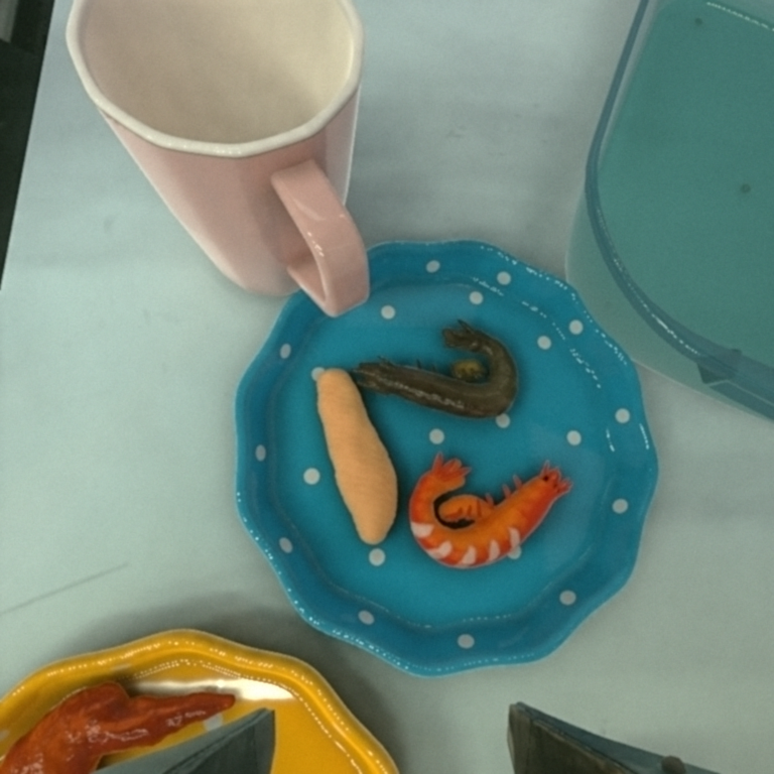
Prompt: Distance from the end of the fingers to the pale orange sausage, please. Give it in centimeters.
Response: Distance from the claw tips to the pale orange sausage is estimated at 9.4 cm.

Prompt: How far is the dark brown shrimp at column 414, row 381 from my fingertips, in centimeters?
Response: The gap from the gripper tips to the dark brown shrimp at column 414, row 381 is around 12.6 cm.

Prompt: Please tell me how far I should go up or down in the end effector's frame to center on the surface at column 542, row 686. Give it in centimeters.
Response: The gripper's vertical error to the surface at column 542, row 686, expressed in its own frame, is 8.2 cm down.

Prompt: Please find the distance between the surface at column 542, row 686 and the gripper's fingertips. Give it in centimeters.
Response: The Euclidean distance from the gripper fingertips to the surface at column 542, row 686 is 13.5 cm.

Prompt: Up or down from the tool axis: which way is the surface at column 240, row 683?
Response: For pointing at the surface at column 240, row 683, the required vertical shift in the gripper's frame is down.

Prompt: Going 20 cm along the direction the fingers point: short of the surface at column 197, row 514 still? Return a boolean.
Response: False

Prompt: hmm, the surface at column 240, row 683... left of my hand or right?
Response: To center on the surface at column 240, row 683, the arm must translate left.

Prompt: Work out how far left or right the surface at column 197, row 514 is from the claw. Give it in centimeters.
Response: Laterally, the surface at column 197, row 514 lies away from the gripper tips by 8.8 cm left.

